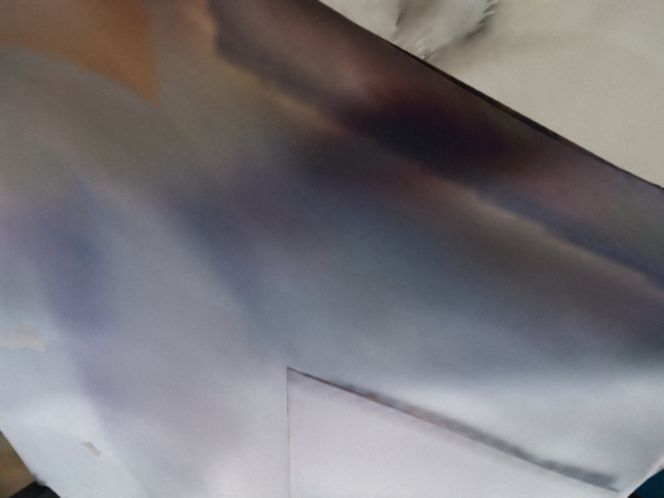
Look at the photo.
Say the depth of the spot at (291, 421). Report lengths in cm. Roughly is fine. About 6 cm
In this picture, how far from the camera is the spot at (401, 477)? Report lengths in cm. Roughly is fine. About 7 cm
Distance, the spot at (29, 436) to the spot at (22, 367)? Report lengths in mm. About 16 mm
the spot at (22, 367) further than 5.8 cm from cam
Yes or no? Yes
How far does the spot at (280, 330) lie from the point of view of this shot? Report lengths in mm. About 55 mm
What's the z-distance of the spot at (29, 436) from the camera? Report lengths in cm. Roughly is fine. About 9 cm
